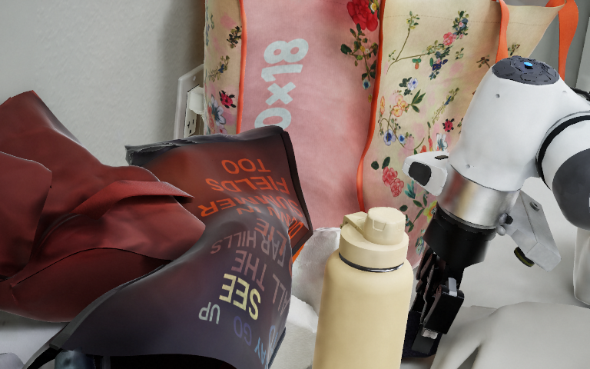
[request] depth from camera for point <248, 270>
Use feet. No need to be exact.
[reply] 5
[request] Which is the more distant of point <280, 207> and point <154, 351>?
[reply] point <280, 207>
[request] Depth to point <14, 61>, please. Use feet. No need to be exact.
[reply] 5
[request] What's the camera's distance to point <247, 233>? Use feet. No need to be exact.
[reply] 5
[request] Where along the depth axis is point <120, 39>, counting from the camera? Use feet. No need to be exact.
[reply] 6
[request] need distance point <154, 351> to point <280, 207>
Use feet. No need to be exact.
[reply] 1
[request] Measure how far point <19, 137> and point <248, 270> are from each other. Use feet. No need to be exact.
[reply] 1
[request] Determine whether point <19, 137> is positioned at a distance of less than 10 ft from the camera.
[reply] Yes.
